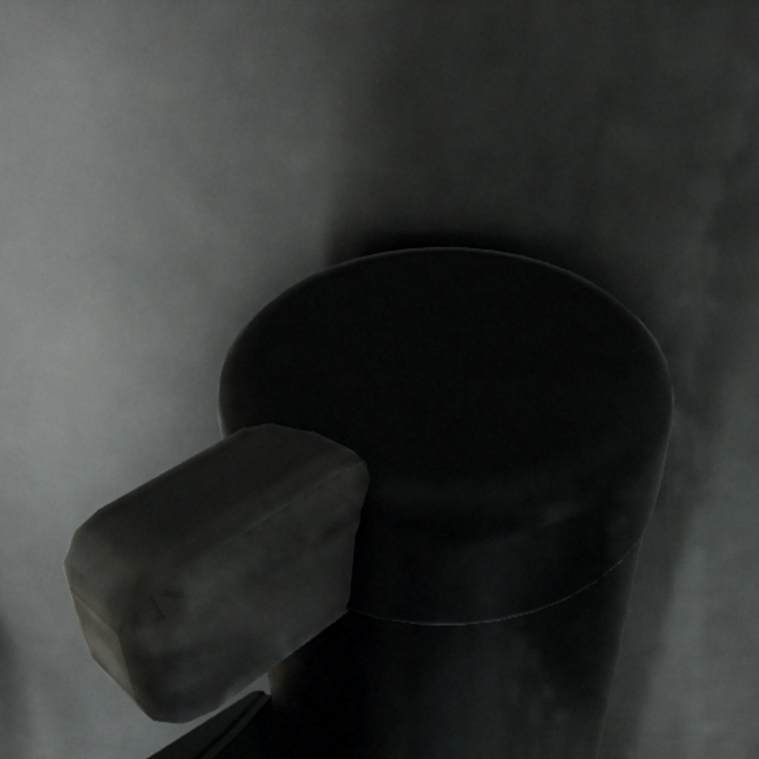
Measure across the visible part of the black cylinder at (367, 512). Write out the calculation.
Physical size ≈ 4.1 cm
Edge pixels: (173, 468), (635, 573)
Apparent size = √((635 − 173)² + (573 − 468)²) = 474 px
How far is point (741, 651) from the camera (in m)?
0.150
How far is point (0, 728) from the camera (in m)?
0.154
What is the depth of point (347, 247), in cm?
10.5
